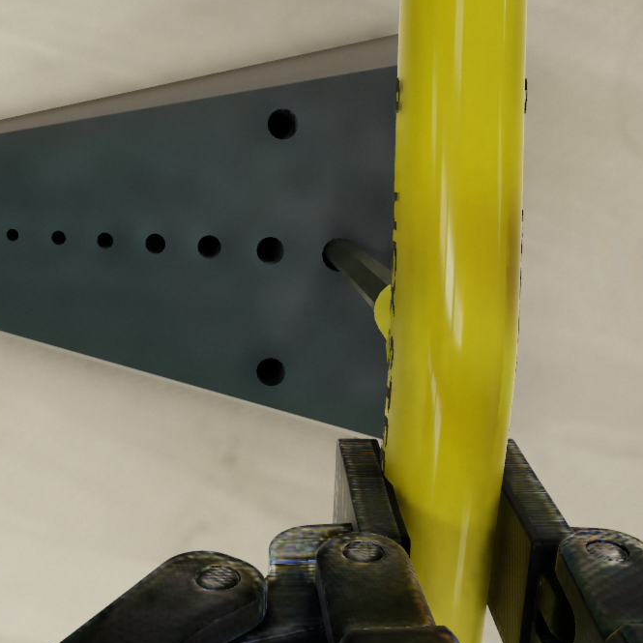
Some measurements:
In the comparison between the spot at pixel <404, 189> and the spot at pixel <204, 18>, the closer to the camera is the spot at pixel <404, 189>.
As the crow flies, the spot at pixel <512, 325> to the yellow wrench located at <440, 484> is 1 inch.
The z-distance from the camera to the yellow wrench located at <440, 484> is 6 inches.
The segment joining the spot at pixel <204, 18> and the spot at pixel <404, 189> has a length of 8 inches.
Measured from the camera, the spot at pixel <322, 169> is 12 inches away.
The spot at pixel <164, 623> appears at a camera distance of 4 inches.
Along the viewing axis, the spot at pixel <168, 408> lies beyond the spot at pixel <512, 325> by 8 inches.
